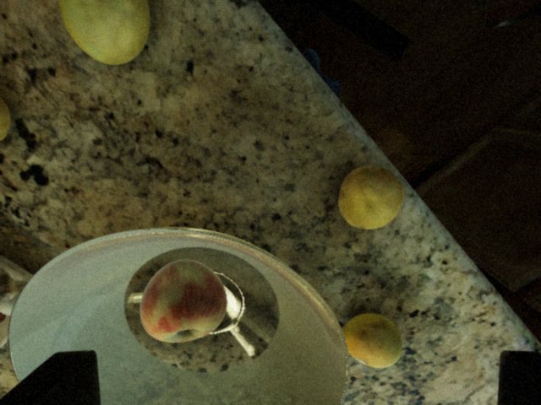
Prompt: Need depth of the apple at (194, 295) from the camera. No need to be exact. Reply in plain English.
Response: The depth is 10 inches.

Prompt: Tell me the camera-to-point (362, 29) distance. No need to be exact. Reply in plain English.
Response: It's roughly 38 inches from the lens.

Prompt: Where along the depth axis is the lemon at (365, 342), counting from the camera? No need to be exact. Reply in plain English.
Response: About 12 inches.

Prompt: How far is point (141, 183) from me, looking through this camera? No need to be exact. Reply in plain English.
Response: It's 11 inches away.

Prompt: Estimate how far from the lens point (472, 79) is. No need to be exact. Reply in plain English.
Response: The depth is 43 inches.

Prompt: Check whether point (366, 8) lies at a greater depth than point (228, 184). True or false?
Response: True.

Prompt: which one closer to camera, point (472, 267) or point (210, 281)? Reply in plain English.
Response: Pretty sure it's point (210, 281).

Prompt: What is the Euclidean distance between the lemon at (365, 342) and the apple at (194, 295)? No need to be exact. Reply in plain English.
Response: Straight line: 7 inches.

